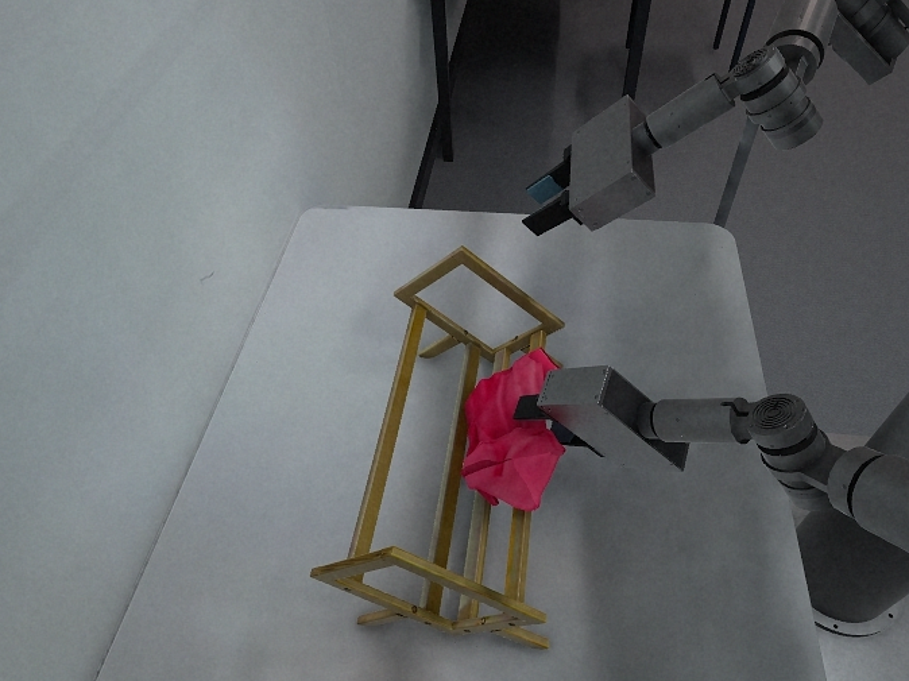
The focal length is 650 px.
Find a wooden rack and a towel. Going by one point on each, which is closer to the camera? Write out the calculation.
Wooden rack: pixel (347, 573), depth: about 63.8 cm
Towel: pixel (521, 479), depth: about 73.0 cm
Comparison: 63.8 < 73.0
Closer to the camera: wooden rack
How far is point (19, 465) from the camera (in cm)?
62.5
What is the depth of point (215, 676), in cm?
74.3
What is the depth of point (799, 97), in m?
0.65
